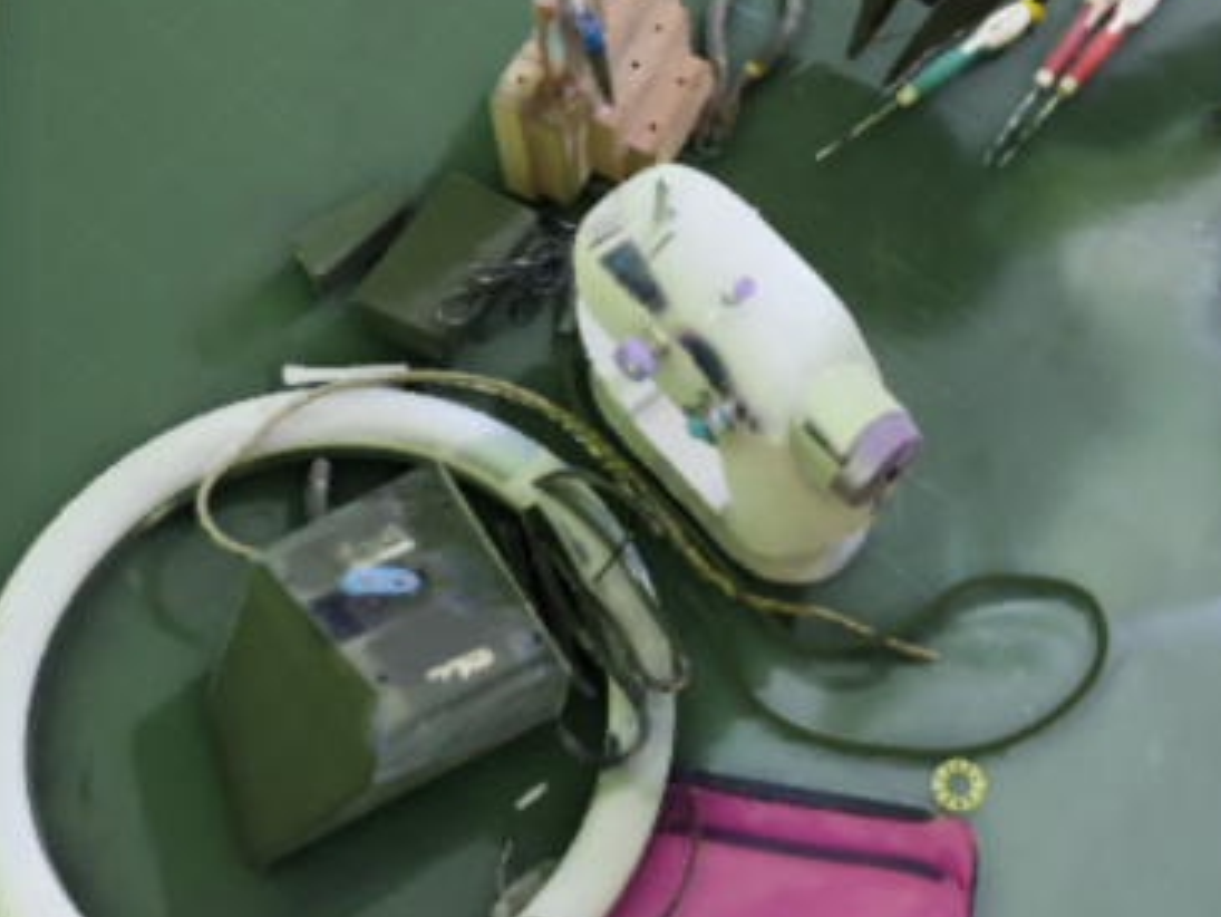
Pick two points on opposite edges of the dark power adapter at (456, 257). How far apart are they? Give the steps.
Physical span ≈ 8.3 cm
Opposite edges: (392, 341), (502, 197)
Apparent span = √((502 - 392)² + (341 - 197)²) = 181 px
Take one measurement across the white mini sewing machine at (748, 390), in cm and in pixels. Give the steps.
Physical span ≈ 16.9 cm
Opposite edges: (589, 217), (870, 522)
Apparent span = √((870 - 589)² + (522 - 217)²) = 415 px
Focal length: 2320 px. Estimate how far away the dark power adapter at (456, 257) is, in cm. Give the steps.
Distance from the camera = focal length × physical span / apparent span = 2320 × 8.3 / 181 = 106.4 cm
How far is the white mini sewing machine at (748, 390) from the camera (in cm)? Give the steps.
Distance from the camera = focal length × physical span / apparent span = 2320 × 16.9 / 415 = 94.5 cm
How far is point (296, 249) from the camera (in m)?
1.090
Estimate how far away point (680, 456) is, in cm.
100.6
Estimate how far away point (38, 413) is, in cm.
105.2
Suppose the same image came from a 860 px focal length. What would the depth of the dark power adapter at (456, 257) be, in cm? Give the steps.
Distance from the camera = focal length × physical span / apparent span = 860 × 8.3 / 181 = 39.4 cm
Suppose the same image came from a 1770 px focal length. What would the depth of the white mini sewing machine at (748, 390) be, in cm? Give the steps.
Distance from the camera = focal length × physical span / apparent span = 1770 × 16.9 / 415 = 72.1 cm
